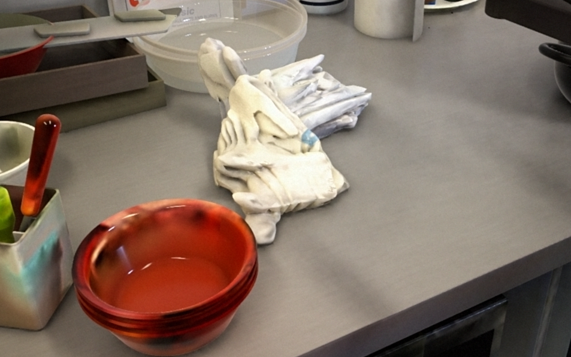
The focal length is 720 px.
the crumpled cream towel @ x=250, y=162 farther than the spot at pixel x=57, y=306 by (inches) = 4.1
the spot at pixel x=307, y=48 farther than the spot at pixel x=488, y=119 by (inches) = 8.1
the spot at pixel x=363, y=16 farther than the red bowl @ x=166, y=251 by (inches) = 19.4
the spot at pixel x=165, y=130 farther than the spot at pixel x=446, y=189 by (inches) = 5.1
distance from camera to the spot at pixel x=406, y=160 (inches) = 34.2
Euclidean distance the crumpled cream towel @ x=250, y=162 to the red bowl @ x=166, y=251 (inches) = 5.8
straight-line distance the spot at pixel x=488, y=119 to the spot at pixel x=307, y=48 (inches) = 13.4
